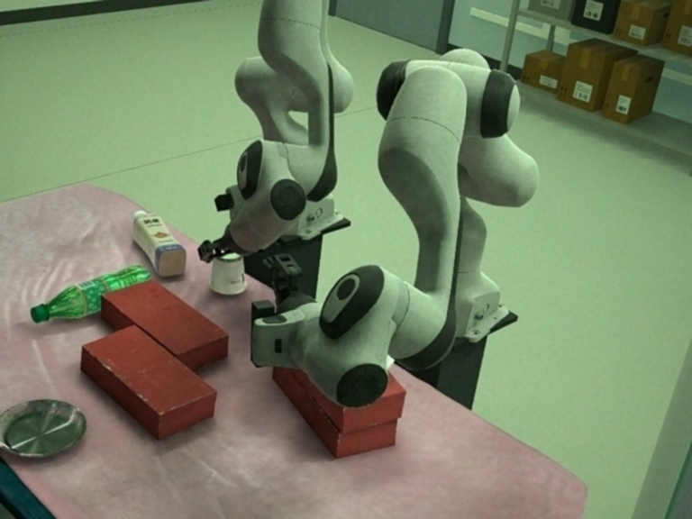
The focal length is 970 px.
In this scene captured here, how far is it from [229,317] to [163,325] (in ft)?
0.586

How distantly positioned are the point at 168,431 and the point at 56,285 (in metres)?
0.521

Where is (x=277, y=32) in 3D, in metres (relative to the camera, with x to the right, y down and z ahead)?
(-0.121, -0.398, 1.711)

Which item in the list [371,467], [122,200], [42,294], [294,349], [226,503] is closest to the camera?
[294,349]

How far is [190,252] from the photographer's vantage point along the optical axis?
2.098 metres

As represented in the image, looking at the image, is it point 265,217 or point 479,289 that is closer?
point 265,217

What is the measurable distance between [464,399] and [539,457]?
414 mm

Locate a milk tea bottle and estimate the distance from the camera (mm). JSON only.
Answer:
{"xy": [168, 261], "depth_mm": 1985}

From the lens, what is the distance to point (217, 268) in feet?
6.328

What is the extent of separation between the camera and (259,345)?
1.317m

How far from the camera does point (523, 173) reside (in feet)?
5.665

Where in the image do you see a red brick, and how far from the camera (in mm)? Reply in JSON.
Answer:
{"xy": [357, 440], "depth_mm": 1552}

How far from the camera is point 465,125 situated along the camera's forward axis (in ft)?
4.772

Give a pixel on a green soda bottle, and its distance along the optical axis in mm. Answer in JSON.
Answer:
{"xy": [74, 302], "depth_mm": 1784}

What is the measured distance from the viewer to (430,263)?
135.1 centimetres

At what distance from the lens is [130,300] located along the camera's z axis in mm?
1800

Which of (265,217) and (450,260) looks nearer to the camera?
(450,260)

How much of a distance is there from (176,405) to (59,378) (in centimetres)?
24.7

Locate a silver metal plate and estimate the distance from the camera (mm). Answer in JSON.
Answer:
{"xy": [22, 421], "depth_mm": 1545}

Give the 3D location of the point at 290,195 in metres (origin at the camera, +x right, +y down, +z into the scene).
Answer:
(-0.096, -0.112, 1.692)

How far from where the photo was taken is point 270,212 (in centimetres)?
168.3
